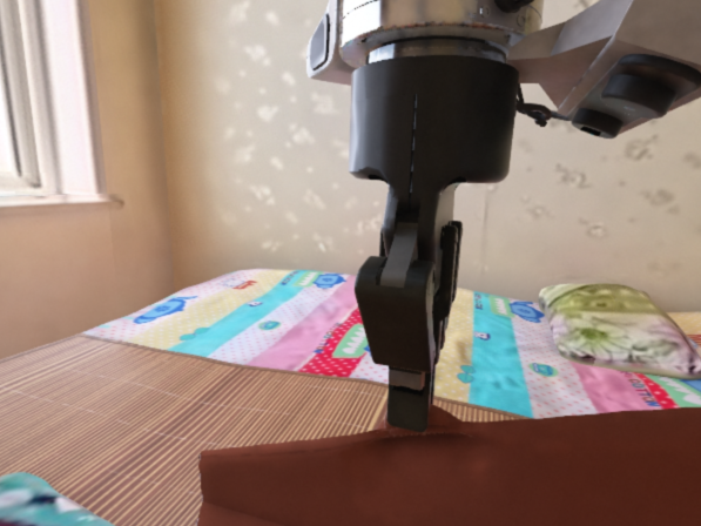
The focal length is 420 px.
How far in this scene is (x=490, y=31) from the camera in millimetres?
157

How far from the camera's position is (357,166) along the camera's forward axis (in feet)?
0.616

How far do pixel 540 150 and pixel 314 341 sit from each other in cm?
83.7

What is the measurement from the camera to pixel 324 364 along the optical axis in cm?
79.0

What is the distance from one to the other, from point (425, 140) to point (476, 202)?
117.4 cm

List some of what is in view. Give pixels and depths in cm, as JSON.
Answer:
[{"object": "small green floral cushion", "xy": [620, 319], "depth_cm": 93.7}]

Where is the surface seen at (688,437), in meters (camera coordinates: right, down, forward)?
(0.147, 0.076, 0.185)

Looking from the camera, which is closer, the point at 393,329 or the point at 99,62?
the point at 393,329

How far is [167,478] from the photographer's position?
0.495 m

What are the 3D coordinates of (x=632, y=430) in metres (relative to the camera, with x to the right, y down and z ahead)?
(0.127, 0.075, 0.191)

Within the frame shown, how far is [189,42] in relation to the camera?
4.881 ft

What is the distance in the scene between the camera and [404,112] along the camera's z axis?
167 mm

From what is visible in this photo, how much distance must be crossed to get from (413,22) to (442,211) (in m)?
0.075

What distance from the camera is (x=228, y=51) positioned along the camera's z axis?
1.447 meters

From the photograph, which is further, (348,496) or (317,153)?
(317,153)

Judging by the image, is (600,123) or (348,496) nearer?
(600,123)

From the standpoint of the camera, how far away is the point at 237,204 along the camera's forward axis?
153.9cm

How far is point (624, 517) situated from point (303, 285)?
1.141 m
